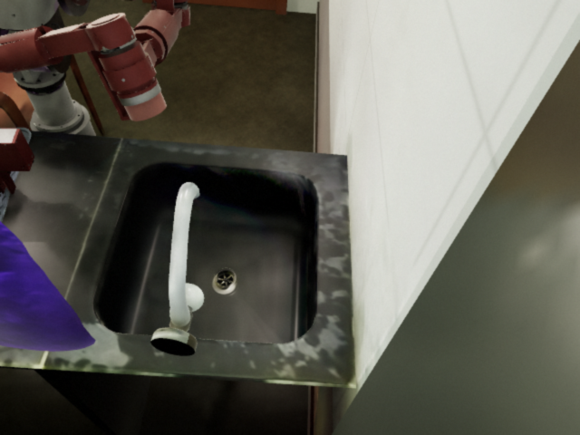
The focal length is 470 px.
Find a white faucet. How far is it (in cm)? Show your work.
Pixel: (175, 343)
Edge pixels: (169, 323), (193, 354)
Size in the image = √((193 - 169)² + (354 - 323)²) = 39 px
Real size ≈ 6.1 cm
Distance = focal length × real size / size in the image = 470 × 6.1 / 39 = 73.5 cm
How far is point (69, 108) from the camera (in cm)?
131.0
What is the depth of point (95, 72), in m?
2.62
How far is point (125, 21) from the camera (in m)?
0.71
